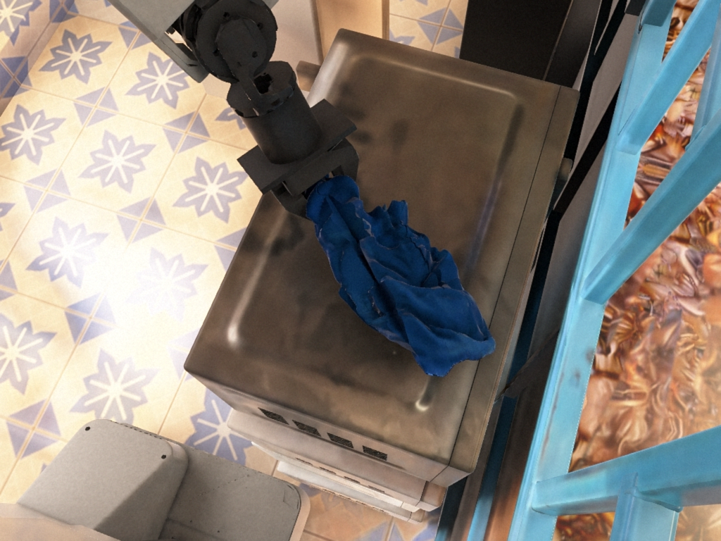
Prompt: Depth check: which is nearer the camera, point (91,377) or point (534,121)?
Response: The closer one is point (534,121).

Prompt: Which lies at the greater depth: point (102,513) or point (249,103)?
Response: Point (102,513), by depth.

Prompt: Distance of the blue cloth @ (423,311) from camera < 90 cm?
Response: Yes.

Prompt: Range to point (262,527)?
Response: Depth: 140 cm.

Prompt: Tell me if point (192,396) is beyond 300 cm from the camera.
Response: No.

